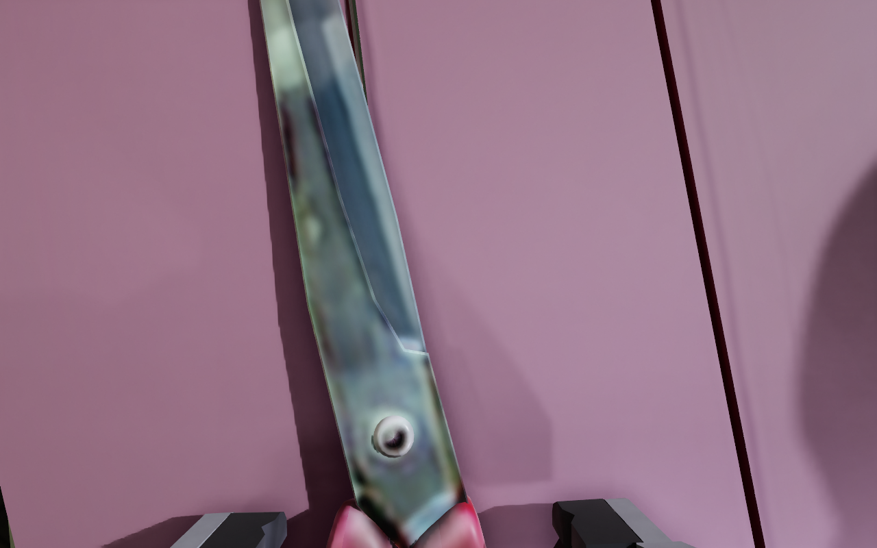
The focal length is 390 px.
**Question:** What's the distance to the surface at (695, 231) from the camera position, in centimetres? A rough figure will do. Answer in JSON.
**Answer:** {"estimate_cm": 9}

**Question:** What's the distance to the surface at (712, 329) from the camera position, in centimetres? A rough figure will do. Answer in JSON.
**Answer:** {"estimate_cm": 9}

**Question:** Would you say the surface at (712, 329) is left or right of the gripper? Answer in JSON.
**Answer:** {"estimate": "right"}

